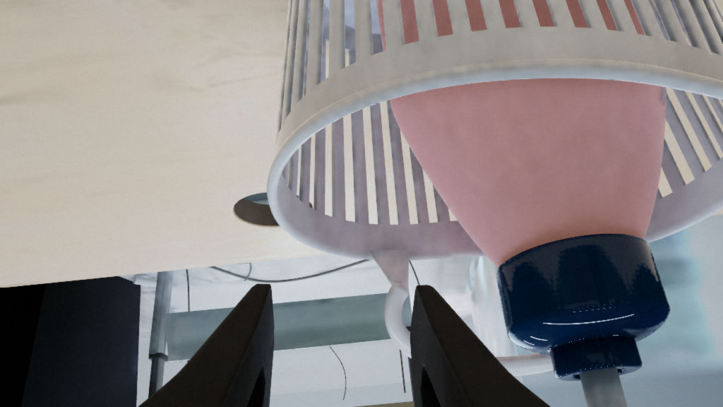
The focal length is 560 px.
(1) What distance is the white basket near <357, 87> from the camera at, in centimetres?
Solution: 11.6 cm
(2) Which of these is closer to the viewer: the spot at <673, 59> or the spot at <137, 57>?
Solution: The spot at <673, 59>
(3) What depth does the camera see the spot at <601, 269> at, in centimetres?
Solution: 12.3 cm
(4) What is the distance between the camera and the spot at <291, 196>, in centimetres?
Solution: 17.1 cm
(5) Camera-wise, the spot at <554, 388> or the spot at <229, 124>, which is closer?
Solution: The spot at <229, 124>
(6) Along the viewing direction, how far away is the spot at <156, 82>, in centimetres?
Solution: 24.3 cm
